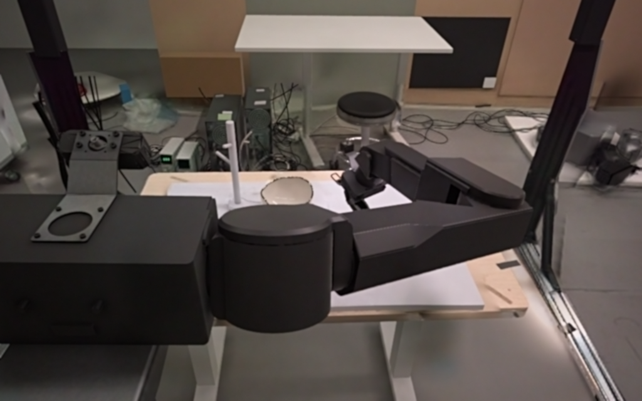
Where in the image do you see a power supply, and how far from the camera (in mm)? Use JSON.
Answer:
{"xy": [190, 151], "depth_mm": 2676}

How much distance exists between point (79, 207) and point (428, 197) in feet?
1.675

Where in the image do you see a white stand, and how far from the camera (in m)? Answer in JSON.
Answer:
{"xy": [234, 201], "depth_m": 1.244}

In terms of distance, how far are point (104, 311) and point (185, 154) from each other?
2.321 metres

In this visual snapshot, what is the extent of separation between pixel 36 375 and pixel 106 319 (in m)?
0.084

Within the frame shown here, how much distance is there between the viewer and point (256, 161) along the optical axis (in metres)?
2.657

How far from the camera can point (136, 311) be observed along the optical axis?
1.421ft

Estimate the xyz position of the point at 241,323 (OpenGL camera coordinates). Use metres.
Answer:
(-0.079, -0.122, -0.440)

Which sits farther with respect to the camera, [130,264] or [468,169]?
[468,169]

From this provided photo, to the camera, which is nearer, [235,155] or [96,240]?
[96,240]

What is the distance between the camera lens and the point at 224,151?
2.450 m

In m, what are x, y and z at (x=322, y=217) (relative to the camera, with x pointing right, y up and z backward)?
(0.002, -0.018, -0.466)

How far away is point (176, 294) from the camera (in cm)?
42.1

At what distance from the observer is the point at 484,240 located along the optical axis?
0.609m

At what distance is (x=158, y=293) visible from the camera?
419 millimetres

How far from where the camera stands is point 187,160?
8.547ft

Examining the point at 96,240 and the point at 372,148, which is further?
the point at 372,148

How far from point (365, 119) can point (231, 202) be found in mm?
1266

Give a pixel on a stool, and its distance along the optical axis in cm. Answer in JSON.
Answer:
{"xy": [366, 110], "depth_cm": 234.8}

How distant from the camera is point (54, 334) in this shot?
1.467 feet
